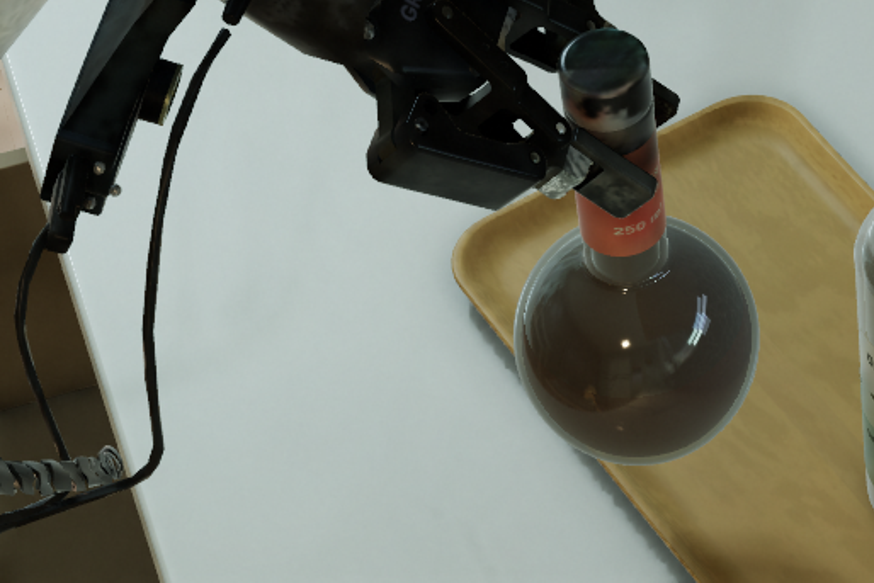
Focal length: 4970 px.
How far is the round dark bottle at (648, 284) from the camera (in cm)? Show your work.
True size ≈ 8.6 cm
Opposite edges: (515, 354), (722, 246)
Size in the image = √((722 − 515)² + (354 − 246)²) = 233 px
Distance from the camera = focal length × true size / size in the image = 4970 × 8.6 / 233 = 183.4 cm
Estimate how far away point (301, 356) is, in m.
1.968
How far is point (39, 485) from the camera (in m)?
1.564
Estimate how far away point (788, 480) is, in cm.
190.2
